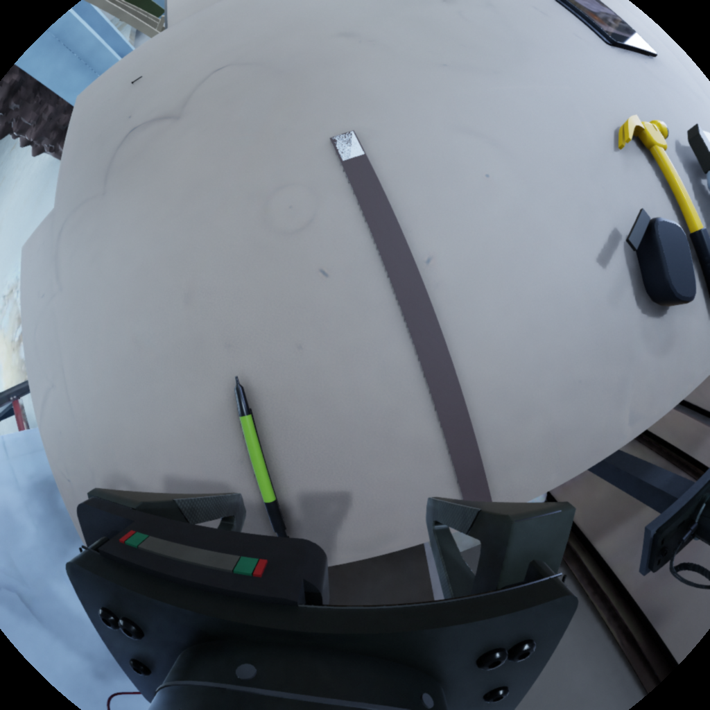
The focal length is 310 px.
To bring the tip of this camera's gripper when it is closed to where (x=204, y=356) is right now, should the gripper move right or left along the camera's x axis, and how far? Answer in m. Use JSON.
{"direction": "left", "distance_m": 0.110}

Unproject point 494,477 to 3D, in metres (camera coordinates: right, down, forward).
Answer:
(0.106, 0.094, 0.207)

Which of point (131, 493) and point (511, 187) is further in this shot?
point (511, 187)

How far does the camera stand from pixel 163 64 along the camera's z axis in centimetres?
23.8

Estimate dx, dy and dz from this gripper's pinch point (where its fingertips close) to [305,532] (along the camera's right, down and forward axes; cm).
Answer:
(-3.0, 7.0, 8.9)

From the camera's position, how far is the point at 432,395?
0.688 feet

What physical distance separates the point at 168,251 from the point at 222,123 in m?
0.142

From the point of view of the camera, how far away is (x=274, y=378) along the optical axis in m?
0.222

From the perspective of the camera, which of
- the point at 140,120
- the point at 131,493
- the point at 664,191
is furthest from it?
the point at 140,120

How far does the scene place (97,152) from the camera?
0.245 m

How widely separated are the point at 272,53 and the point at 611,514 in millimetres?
1363

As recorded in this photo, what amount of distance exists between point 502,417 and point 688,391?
0.243m

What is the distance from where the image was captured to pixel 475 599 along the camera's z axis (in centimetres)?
3.8

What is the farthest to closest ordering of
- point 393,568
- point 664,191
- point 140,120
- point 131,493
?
point 393,568, point 140,120, point 664,191, point 131,493

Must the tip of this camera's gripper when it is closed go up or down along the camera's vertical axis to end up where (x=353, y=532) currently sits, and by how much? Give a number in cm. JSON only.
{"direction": "down", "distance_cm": 6.6}

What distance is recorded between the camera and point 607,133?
0.190 m

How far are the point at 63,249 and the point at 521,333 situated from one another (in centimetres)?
50.4

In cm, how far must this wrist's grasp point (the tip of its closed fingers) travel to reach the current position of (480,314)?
16.2

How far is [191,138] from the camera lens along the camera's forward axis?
229mm

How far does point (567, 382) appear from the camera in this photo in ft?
0.661

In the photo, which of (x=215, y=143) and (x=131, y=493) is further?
(x=215, y=143)

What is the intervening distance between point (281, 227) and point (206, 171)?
4.20 inches

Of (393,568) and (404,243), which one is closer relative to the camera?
(404,243)

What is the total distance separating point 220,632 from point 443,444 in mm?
199

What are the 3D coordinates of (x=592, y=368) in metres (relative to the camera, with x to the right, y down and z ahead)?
(0.192, 0.011, 0.199)

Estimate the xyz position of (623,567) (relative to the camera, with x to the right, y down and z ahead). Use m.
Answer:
(0.763, 0.604, 0.485)

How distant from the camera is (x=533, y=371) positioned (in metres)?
0.204
